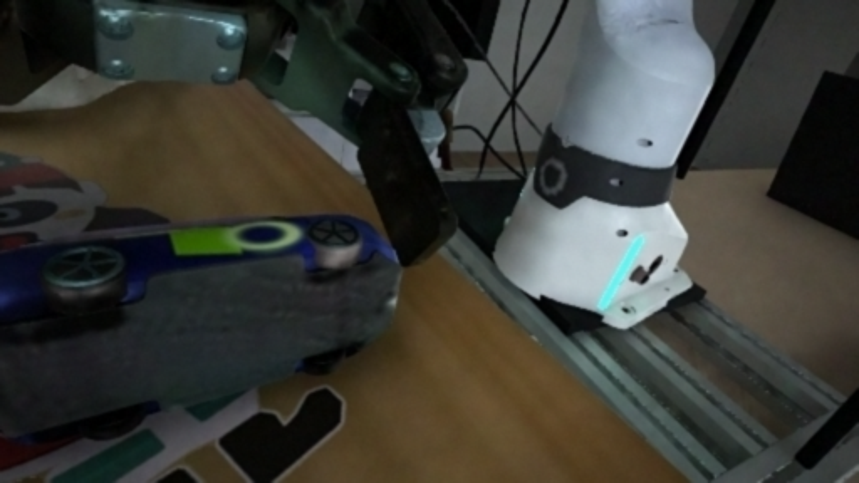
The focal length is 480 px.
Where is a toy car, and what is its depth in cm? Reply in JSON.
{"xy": [202, 319], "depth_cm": 7.9}
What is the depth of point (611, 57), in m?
0.36
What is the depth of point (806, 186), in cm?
96.2
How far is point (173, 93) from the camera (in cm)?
23.0
